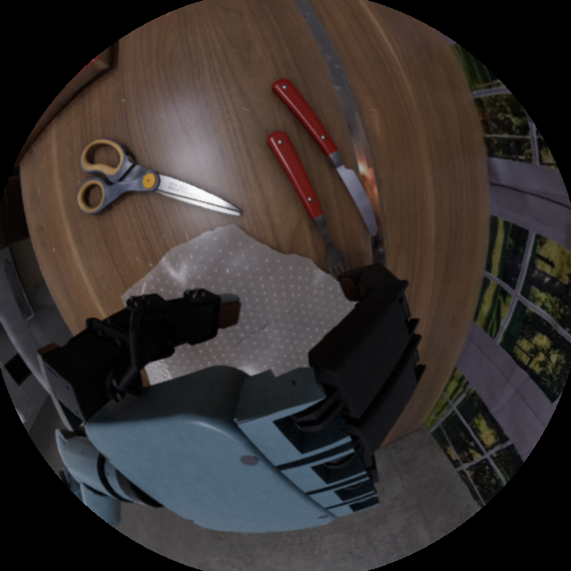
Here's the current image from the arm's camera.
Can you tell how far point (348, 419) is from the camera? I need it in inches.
2.1 inches

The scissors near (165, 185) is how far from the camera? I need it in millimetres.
150 millimetres

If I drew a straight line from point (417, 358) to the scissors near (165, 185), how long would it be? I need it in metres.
0.229 metres

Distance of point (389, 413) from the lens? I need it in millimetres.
57 millimetres

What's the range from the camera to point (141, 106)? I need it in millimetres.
112 millimetres

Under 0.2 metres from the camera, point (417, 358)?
yes

